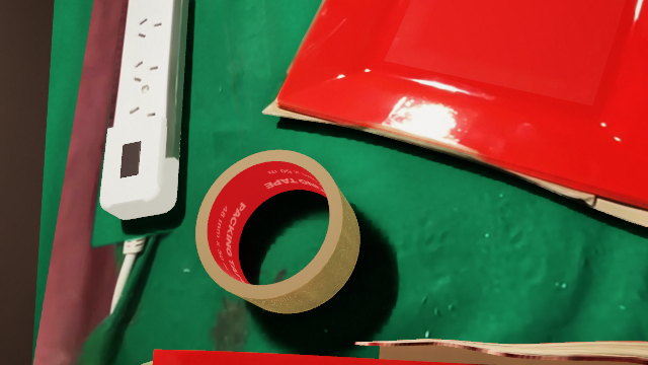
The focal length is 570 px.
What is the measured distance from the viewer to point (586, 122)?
34.5cm

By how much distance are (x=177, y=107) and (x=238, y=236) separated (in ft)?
0.38

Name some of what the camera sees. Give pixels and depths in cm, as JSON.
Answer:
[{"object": "beige tape roll", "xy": [342, 238], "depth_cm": 32.4}, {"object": "white power strip", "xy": [136, 126], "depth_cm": 41.3}]

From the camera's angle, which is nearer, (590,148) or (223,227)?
(590,148)

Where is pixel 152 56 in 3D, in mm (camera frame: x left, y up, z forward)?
(131, 96, 436)

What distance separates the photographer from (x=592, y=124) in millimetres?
343

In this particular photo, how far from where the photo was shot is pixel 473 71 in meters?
0.38

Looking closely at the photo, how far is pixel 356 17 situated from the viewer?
0.41 metres

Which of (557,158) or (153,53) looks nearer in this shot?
(557,158)

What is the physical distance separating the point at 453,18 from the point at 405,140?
102 mm

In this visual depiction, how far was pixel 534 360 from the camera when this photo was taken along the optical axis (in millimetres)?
241

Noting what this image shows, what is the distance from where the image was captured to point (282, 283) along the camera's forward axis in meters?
0.32

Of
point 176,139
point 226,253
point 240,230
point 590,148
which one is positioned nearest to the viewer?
point 590,148

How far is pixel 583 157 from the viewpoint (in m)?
0.33

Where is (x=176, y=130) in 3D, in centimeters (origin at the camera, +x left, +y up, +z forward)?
(10.9, 3.9, 42.3)

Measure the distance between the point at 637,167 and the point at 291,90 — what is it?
0.22 meters

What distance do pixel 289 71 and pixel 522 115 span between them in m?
0.16

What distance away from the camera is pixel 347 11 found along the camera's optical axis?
41.6 cm
